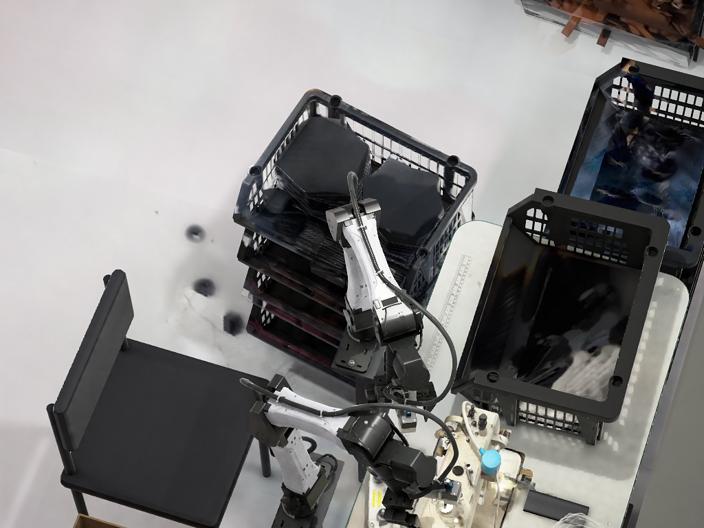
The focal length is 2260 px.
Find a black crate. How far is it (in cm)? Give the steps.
Position in the image: (530, 339)
Endpoints: (529, 424), (589, 200)
Size in pixels = √((589 - 529)² + (424 - 200)²) = 232 px
Physical size ≈ 48.1 cm
Distance = focal length · physical size / size in pixels = 2260 · 48.1 / 232 = 468.6 cm
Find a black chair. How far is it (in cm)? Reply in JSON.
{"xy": [193, 434], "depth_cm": 498.0}
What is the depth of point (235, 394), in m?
5.026
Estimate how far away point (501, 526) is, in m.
4.560
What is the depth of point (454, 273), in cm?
483.8
